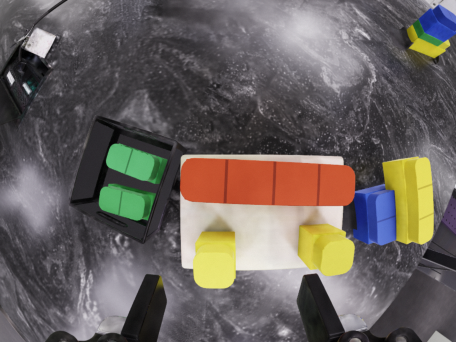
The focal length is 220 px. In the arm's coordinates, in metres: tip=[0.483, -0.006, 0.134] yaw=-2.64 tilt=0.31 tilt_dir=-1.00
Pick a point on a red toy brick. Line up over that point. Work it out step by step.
Red toy brick: at (269, 185)
Where the gripper would land: (231, 257)
Offset right in the image ≈ 0.024 m
Offset up in the image ≈ 0.048 m
Image right, in the arm's axes = (cos(yaw), sin(yaw)) = (cos(-2.64), sin(-2.64)) = (-0.877, -0.481)
Image up, in the arm's axes = (-sin(yaw), cos(yaw)) = (0.481, -0.877)
Move = offset right × image right + offset up × image up = 0.024 × (-0.877, -0.481) + 0.048 × (0.481, -0.877) = (0.002, -0.054) m
Target = tip + move = (0.483, -0.006) + (0.002, -0.054) = (0.485, -0.060) m
Distance to move = √(0.002² + (-0.054)²) = 0.054 m
Already lined up (within 0.02 m)? 0.054 ≥ 0.02, so no
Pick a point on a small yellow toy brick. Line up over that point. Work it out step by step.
Small yellow toy brick: at (205, 269)
Where the gripper would land: (231, 257)
Offset right in the image ≈ -0.018 m
Offset up in the image ≈ -0.010 m
Image right, in the arm's axes = (cos(yaw), sin(yaw)) = (cos(-2.64), sin(-2.64)) = (-0.877, -0.481)
Image up, in the arm's axes = (-sin(yaw), cos(yaw)) = (0.481, -0.877)
Move = offset right × image right + offset up × image up = -0.018 × (-0.877, -0.481) + (-0.010) × (0.481, -0.877) = (0.011, 0.017) m
Target = tip + move = (0.483, -0.006) + (0.011, 0.017) = (0.494, 0.011) m
Distance to move = √(0.011² + 0.017²) = 0.02025 m
Already lined up (within 0.02 m)? 0.02025 ≥ 0.02, so no
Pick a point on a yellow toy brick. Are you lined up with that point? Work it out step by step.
Yellow toy brick: at (414, 208)
Where the gripper would land: (231, 257)
Offset right in the image ≈ 0.189 m
Offset up in the image ≈ 0.021 m
Image right, in the arm's axes = (cos(yaw), sin(yaw)) = (cos(-2.64), sin(-2.64)) = (-0.877, -0.481)
Image up, in the arm's axes = (-sin(yaw), cos(yaw)) = (0.481, -0.877)
Move = offset right × image right + offset up × image up = 0.189 × (-0.877, -0.481) + 0.021 × (0.481, -0.877) = (-0.156, -0.109) m
Target = tip + move = (0.483, -0.006) + (-0.156, -0.109) = (0.327, -0.115) m
Distance to move = √((-0.156)² + (-0.109)²) = 0.190 m
Lined up (within 0.02 m)? 0.190 ≥ 0.02, so no
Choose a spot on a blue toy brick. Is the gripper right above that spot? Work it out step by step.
Blue toy brick: at (373, 209)
Where the gripper would land: (231, 257)
Offset right in the image ≈ 0.157 m
Offset up in the image ≈ 0.019 m
Image right, in the arm's axes = (cos(yaw), sin(yaw)) = (cos(-2.64), sin(-2.64)) = (-0.877, -0.481)
Image up, in the arm's axes = (-sin(yaw), cos(yaw)) = (0.481, -0.877)
Move = offset right × image right + offset up × image up = 0.157 × (-0.877, -0.481) + 0.019 × (0.481, -0.877) = (-0.129, -0.092) m
Target = tip + move = (0.483, -0.006) + (-0.129, -0.092) = (0.354, -0.098) m
Distance to move = √((-0.129)² + (-0.092)²) = 0.158 m
Lined up (within 0.02 m)? 0.158 ≥ 0.02, so no
